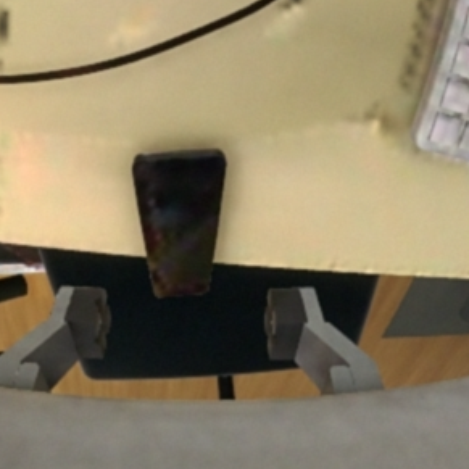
**The black rectangular slab seen at (190, 207) less wide than 80 mm? Return a boolean.**
true

**Guess how far the black rectangular slab seen at (190, 207) is from the lens.**
Around 188 mm.

